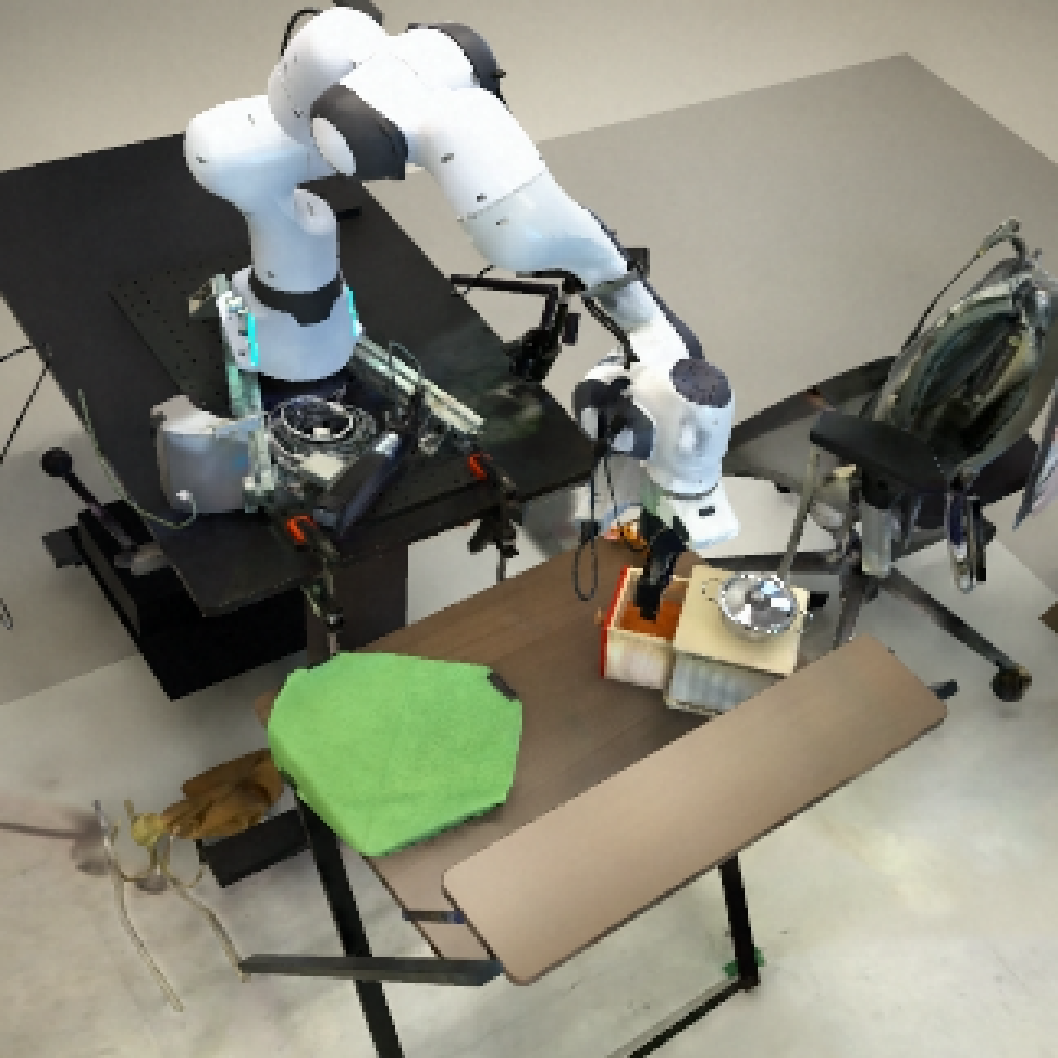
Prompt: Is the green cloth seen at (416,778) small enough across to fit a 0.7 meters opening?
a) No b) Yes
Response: b

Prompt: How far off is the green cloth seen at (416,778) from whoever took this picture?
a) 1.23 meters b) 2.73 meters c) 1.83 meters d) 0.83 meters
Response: c

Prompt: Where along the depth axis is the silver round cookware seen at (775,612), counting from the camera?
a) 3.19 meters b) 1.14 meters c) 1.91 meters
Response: c

